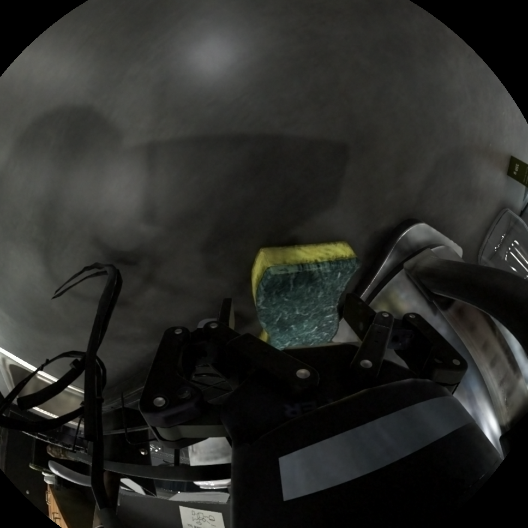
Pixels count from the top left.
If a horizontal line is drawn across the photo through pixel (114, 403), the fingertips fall above it.
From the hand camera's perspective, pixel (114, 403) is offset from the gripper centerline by 0.213 metres down.
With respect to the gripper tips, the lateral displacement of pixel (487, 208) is 0.298 metres right.
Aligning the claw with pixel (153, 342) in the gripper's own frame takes 0.127 metres left and 0.053 metres down.
